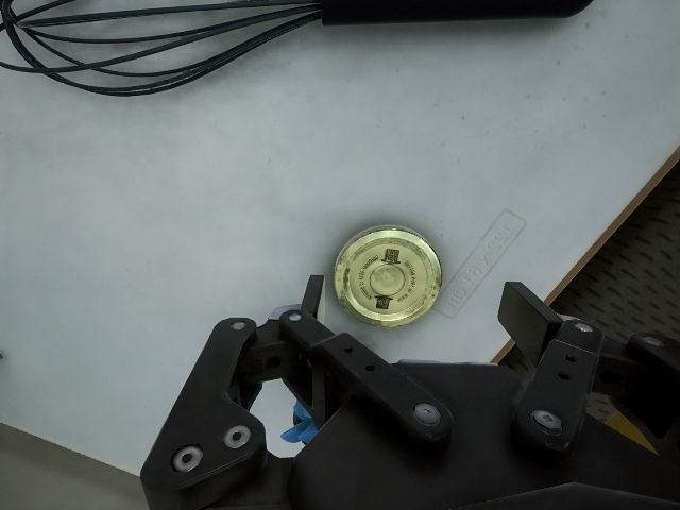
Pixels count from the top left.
Judge whether the gold jar lid located at (385, 288) lies more than 40 cm away from the camera. True or false? False
Compare the depth of the spot at (363, 105) and the spot at (589, 455); which is closer to the camera? The spot at (589, 455)
Let me know how far beyond the spot at (68, 257) the spot at (669, 208) sits along the viewing direction. 4.1 cm
Compute the norm of the vector from the black whisk located at (521, 10) to the gold jar lid located at (385, 288). 14.9 cm
What's the depth to the black whisk located at (521, 10)? 14.1 cm
